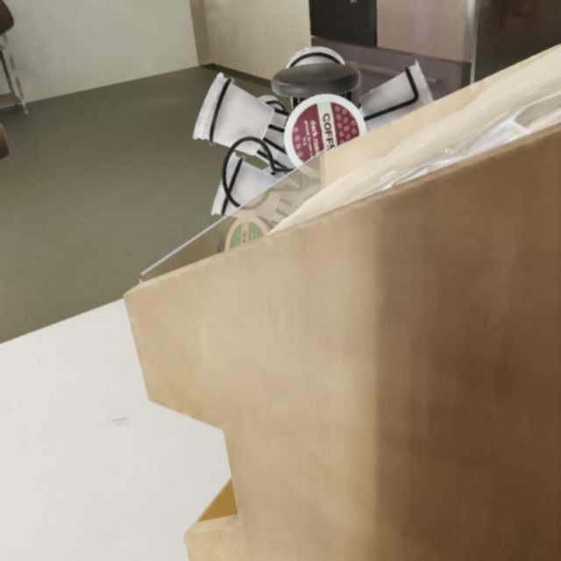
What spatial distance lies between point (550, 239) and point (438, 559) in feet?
0.419

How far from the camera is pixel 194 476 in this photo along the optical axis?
57.1 cm

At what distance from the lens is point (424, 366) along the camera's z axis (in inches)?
6.93

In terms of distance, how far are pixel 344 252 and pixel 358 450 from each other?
7.4 centimetres

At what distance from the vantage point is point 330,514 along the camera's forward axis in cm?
23.2

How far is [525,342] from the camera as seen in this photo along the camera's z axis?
0.156m

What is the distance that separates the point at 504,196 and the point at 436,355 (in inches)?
1.99

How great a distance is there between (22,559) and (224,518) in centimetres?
31.4

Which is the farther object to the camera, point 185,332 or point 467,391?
point 185,332

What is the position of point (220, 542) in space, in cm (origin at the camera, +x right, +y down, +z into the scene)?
(-2.7, 12.0, 28.5)

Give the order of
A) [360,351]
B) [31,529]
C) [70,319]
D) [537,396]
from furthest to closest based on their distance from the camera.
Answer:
1. [70,319]
2. [31,529]
3. [360,351]
4. [537,396]

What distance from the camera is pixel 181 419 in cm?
63.7

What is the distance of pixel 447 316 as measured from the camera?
0.164 m

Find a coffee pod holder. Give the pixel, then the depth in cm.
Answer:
(330,78), 40.9 cm

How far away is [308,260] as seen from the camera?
17.9cm

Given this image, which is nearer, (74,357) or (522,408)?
(522,408)

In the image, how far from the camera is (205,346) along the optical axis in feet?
0.730

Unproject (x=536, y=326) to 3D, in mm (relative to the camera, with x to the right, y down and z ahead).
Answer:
(63, 11, 152)
